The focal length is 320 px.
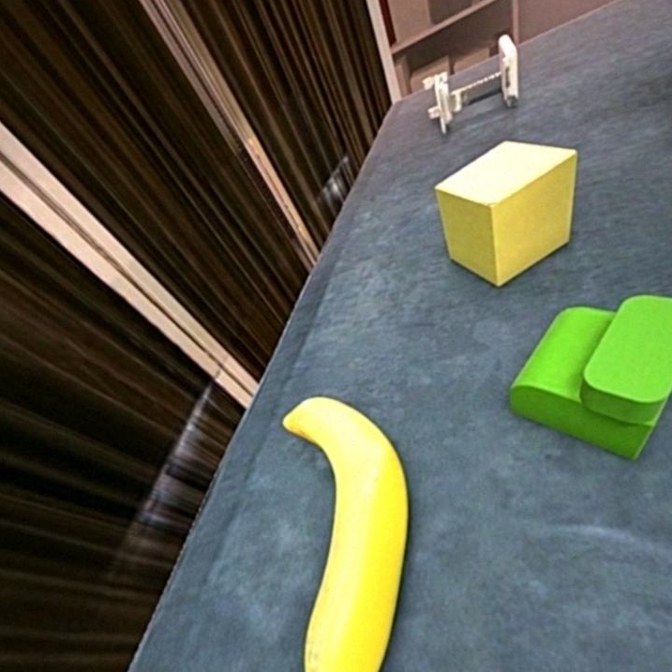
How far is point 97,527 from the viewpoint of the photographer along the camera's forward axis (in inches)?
16.06

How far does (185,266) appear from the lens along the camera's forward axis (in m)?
0.664

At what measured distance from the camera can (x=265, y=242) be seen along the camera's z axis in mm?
937

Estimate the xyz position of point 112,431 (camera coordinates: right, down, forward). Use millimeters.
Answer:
(-311, 145, 466)

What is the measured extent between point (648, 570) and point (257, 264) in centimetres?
87.1

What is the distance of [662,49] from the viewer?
0.431 metres

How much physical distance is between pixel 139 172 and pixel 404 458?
2.185 feet

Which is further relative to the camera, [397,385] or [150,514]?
[150,514]

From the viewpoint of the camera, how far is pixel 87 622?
36.5 cm

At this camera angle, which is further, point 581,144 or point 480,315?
point 581,144

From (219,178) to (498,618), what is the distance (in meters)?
0.905

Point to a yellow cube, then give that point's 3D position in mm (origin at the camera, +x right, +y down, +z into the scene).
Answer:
(491, 225), at (113, -74, 235)

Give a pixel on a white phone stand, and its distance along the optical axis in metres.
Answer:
(479,94), 0.509 metres

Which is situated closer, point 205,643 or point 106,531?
point 205,643

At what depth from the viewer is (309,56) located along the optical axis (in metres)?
0.978

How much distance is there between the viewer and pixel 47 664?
0.325 m

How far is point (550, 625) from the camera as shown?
114 mm

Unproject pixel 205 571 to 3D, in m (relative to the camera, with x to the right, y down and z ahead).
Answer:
(-0.087, 0.163, 0.204)

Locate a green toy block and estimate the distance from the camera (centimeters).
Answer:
(600, 365), 13.2 centimeters

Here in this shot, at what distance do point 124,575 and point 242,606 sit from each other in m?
0.368

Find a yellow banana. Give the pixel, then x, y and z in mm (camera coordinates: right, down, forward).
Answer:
(372,556), at (18, 105, 136)
